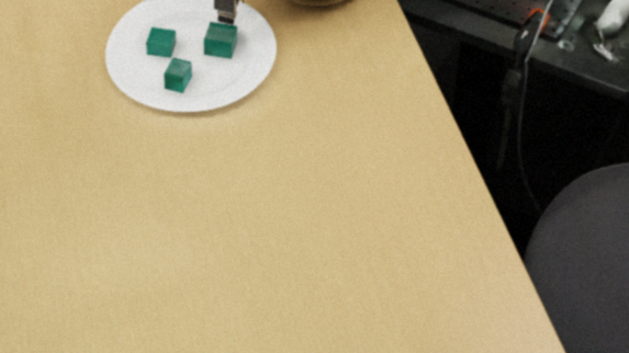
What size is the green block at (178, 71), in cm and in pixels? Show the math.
True size ≈ 4.3 cm
Edges: (174, 90), (181, 59)
Size in the image = √((181 − 174)² + (90 − 59)²) = 32 px
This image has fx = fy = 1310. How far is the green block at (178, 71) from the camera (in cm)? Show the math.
Depth = focal length × true size ÷ size in the image = 1310 × 4.3 ÷ 32 = 176.0 cm
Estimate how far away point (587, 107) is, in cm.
285.4
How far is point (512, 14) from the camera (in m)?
2.016
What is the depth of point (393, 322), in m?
1.500
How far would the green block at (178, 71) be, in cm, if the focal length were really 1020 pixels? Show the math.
Depth = focal length × true size ÷ size in the image = 1020 × 4.3 ÷ 32 = 137.1 cm
